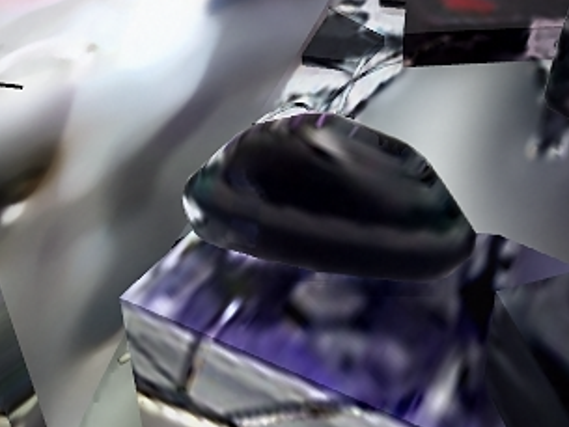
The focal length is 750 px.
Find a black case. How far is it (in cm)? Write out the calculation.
Location: (383, 206)
Edge pixels: (201, 164), (471, 224)
Size in pixels = √((471 - 201)² + (224 - 164)²) = 277 px
True size ≈ 12.3 cm
Distance = focal length · true size / size in pixels = 750 · 12.3 / 277 = 33.3 cm
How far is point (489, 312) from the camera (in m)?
0.341
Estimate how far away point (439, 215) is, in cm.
31.2
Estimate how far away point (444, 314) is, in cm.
34.0
